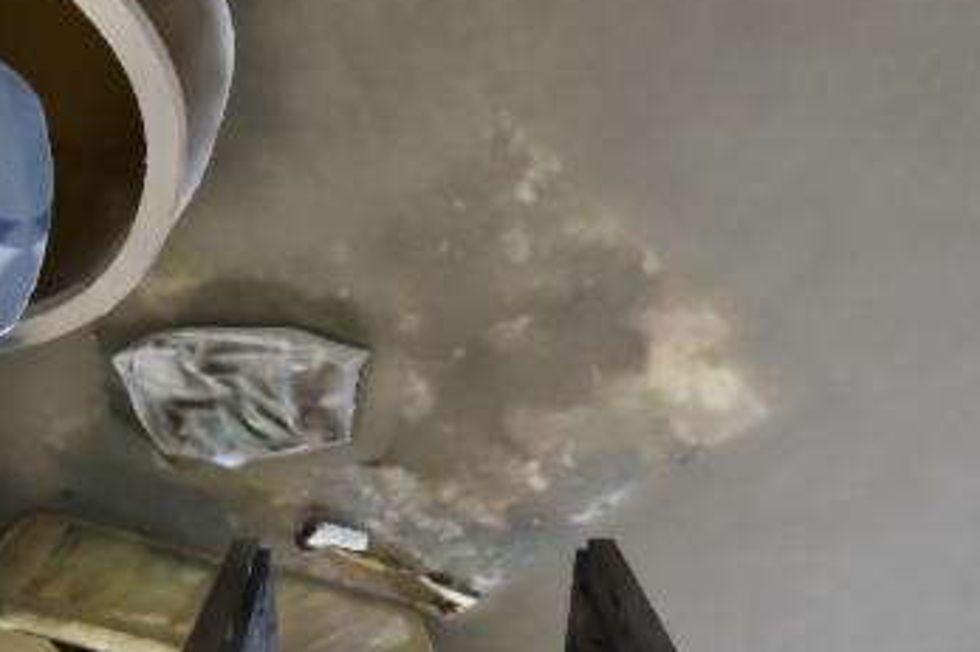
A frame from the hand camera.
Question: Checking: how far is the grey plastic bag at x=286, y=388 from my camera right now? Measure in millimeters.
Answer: roughly 682mm

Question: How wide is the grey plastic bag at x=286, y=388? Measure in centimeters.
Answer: roughly 23.4cm

